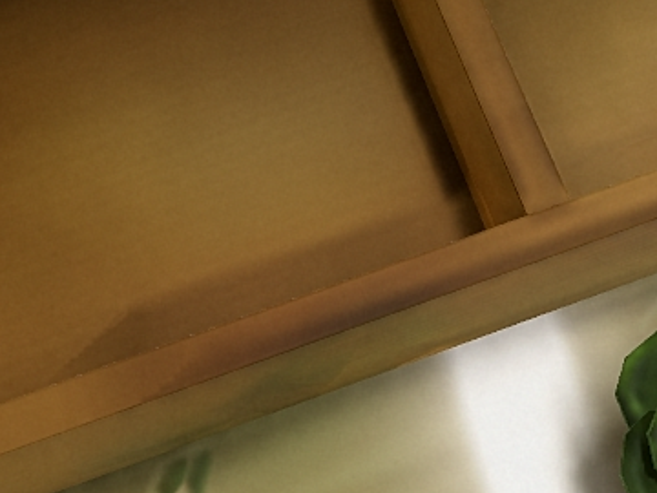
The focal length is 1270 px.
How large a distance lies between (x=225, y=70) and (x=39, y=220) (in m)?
0.052

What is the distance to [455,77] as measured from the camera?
0.798ft

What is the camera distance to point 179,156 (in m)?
0.277

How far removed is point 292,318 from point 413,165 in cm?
6.6

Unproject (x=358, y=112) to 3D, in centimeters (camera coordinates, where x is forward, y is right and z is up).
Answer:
(27.8, 0.7, 2.9)

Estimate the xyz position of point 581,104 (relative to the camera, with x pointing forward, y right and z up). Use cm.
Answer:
(27.5, 5.5, 3.1)

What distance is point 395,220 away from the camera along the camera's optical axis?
27.0 cm

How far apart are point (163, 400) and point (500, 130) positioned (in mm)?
76

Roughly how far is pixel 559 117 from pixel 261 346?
0.095 meters

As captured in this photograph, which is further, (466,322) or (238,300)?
(238,300)

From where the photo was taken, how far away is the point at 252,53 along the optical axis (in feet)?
0.930

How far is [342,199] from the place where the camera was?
272 millimetres

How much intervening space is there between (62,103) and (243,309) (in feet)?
0.208

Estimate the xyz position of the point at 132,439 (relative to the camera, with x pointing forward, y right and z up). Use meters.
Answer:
(0.238, -0.036, -0.035)

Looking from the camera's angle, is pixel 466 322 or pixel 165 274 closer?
pixel 466 322

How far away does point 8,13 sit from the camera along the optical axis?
0.290 m

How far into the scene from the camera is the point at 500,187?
0.236 m

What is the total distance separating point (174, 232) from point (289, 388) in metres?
0.048

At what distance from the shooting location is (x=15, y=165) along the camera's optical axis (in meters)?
0.279

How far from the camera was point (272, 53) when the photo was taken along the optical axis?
0.283 metres

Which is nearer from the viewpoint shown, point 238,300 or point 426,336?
point 426,336
